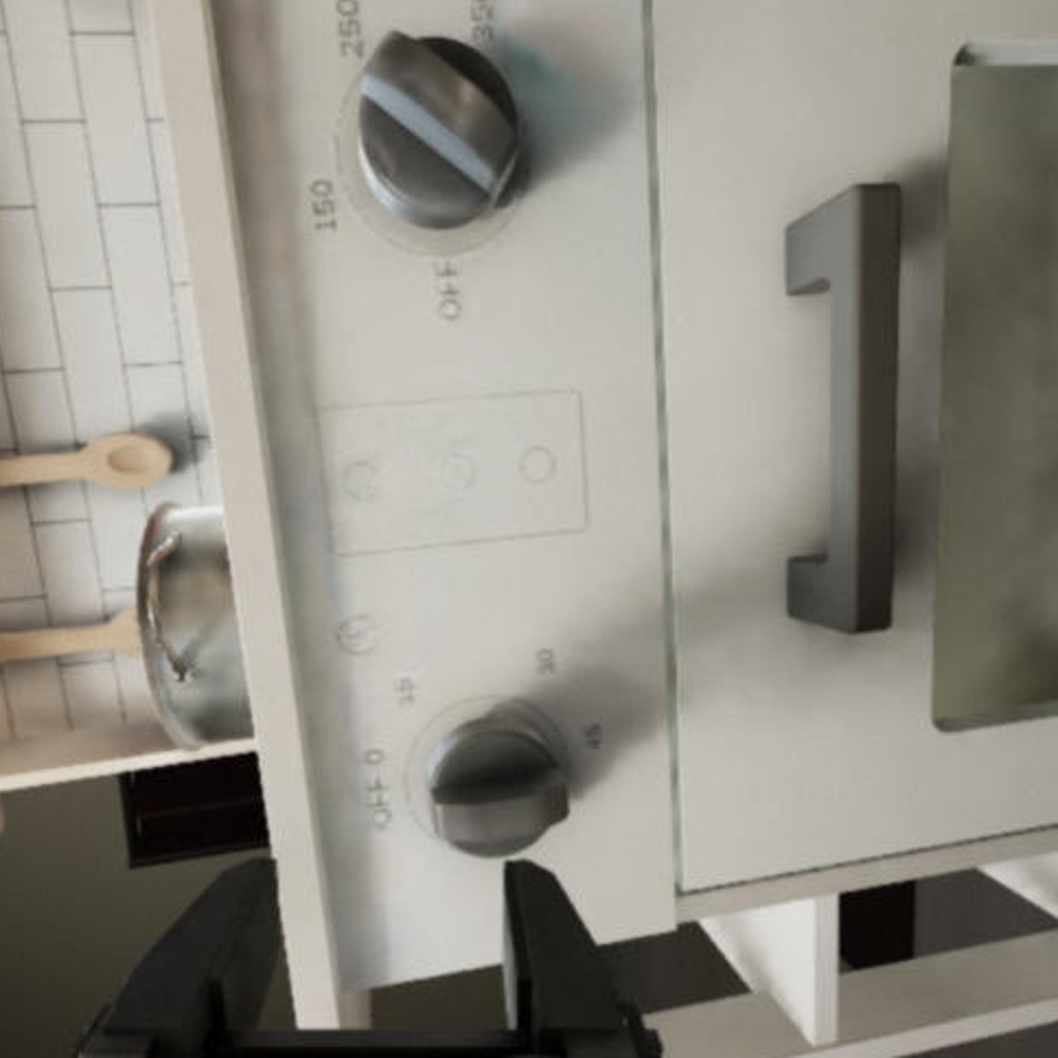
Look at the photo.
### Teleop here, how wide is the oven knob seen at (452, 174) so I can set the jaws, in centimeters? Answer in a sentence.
Measured across, the oven knob seen at (452, 174) comes to 4.0 cm.

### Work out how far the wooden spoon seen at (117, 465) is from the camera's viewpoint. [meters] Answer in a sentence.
The camera sees the wooden spoon seen at (117, 465) at a depth of 0.386 m.

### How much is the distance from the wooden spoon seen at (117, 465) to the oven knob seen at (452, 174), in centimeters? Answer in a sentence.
The 3D distance between the wooden spoon seen at (117, 465) and the oven knob seen at (452, 174) comes to 31.9 cm.

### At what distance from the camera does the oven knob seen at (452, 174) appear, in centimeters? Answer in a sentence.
The camera sees the oven knob seen at (452, 174) at a depth of 15.0 cm.

